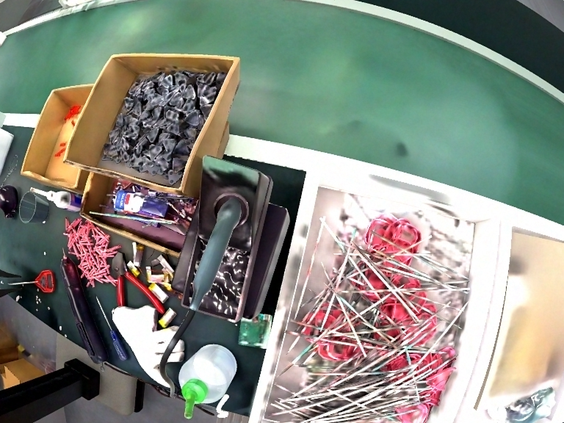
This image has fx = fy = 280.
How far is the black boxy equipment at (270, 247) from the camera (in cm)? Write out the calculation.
Actual size: about 13.3 cm
Opposite edges: (254, 317), (280, 206)
Size in pixels = sqrt((280 - 254)^2 + (317 - 206)^2) = 114 px
Distance = focal length * actual size / size in pixels = 280 * 13.3 / 114 = 32.7 cm
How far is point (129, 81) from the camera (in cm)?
38.2
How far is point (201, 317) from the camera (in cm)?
38.5
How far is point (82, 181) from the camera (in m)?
0.370
